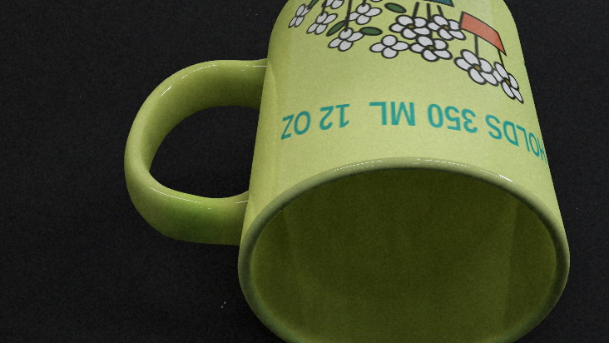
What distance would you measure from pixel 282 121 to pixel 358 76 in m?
0.02

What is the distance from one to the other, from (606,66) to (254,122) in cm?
14.7

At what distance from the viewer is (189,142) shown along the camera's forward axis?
33.0 cm

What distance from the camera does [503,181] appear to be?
0.653 feet

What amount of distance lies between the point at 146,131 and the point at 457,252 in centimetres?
10.3

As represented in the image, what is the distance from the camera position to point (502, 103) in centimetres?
22.3

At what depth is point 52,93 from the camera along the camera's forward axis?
1.160 ft

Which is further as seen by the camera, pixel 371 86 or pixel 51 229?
pixel 51 229

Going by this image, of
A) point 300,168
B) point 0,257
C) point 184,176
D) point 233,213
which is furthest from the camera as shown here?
point 184,176

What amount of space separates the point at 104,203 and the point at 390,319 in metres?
0.11

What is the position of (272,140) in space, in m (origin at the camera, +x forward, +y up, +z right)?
(0.229, 0.008, -0.008)

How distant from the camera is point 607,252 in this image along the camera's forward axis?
28.5 centimetres

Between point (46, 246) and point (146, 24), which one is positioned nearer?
point (46, 246)

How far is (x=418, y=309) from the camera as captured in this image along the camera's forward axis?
26.6 centimetres

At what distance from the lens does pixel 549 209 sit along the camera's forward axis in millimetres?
207

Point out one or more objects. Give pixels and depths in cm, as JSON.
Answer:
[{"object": "yellow mug", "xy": [457, 256], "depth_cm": 27.4}]

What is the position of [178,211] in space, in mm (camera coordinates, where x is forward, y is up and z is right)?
(233, -11, -33)

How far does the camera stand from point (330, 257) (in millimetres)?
276
